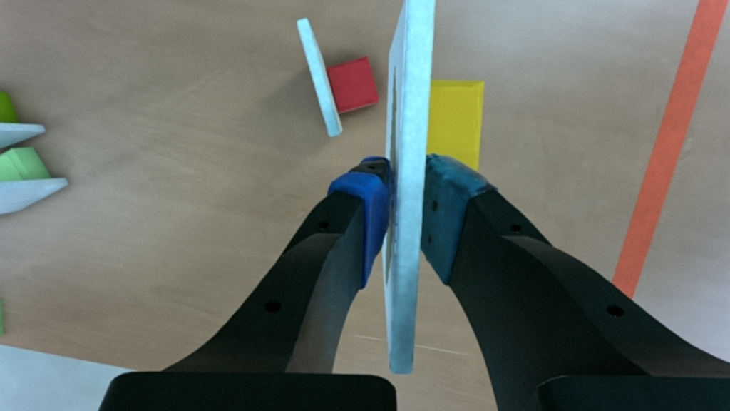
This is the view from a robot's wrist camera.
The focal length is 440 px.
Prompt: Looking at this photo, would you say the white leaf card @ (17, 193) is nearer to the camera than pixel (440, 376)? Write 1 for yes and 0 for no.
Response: 1

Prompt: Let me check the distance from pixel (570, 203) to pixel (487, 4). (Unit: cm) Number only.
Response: 16.0

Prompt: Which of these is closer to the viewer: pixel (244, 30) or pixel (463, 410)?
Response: pixel (244, 30)

